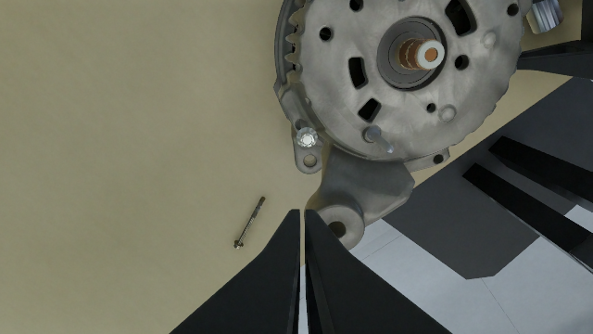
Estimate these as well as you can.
How far from the camera would you say the long dark bolt at (x=239, y=242) is? No need to be exact.
Answer:
Around 0.33 metres
What distance separates the grey alternator at (x=398, y=64) from the camera? No need to be exact.
Answer:
Around 0.16 metres
Compared to the surface at (x=215, y=122), how much farther from the lens is the surface at (x=398, y=219)? No need to be exact.
Answer:
Around 0.62 metres
Depth reading at the surface at (x=161, y=131)? No need to be exact.
Answer:
Around 0.30 metres
Who is nearer to the camera, the surface at (x=544, y=262) or the surface at (x=472, y=51)?
Answer:
The surface at (x=472, y=51)
If I drew a straight line from the surface at (x=51, y=153) to the grey alternator at (x=398, y=64), how long would it be? No need to be exact.
Answer:
Around 0.32 metres
The surface at (x=51, y=153) nearer to the lens than the surface at (x=556, y=306)? (yes/no)
Answer:
Yes
How far from the long dark bolt at (x=239, y=242) is the surface at (x=398, y=219)? No need to be exact.
Answer:
Around 0.69 metres
